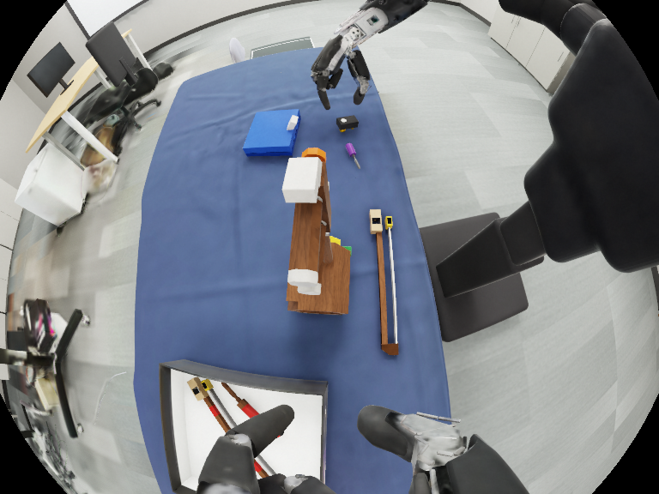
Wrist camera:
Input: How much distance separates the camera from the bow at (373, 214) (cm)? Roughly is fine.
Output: ~40 cm.
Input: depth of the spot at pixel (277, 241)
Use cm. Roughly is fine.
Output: ~42 cm.
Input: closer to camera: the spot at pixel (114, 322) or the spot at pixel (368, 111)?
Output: The spot at pixel (368, 111).
